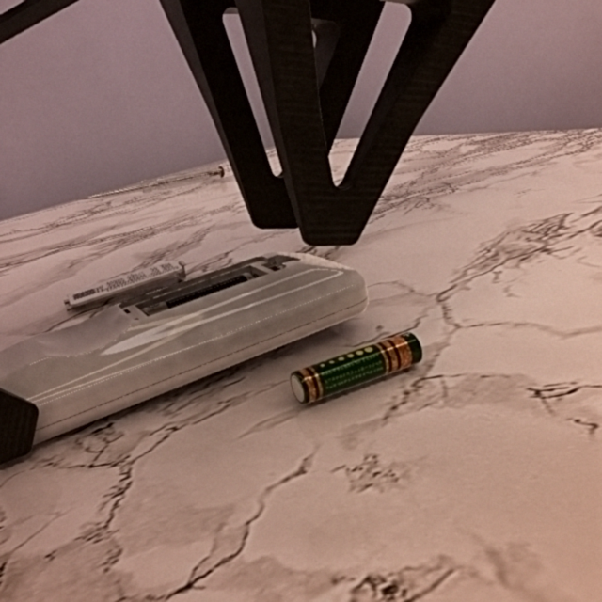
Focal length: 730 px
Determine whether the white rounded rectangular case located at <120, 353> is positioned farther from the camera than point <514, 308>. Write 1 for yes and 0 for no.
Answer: 0
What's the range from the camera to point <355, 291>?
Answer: 25.5 cm.
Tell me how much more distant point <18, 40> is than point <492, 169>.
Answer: 17.1 cm.
